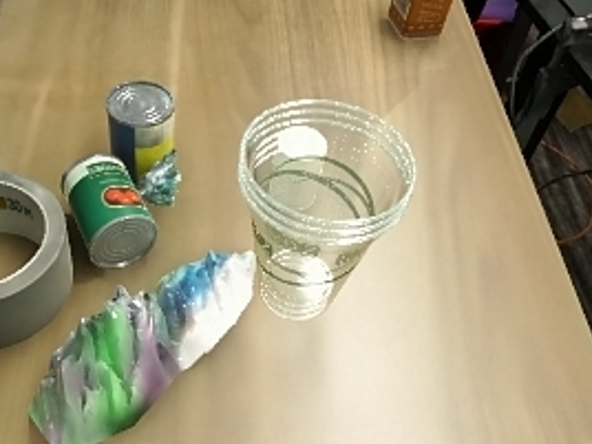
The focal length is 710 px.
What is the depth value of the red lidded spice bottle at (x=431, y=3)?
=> 64.3 centimeters.
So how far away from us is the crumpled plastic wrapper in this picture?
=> 39.4 centimeters.
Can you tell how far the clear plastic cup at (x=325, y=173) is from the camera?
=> 43.5 centimeters.
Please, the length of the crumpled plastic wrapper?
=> 15.6 centimeters.
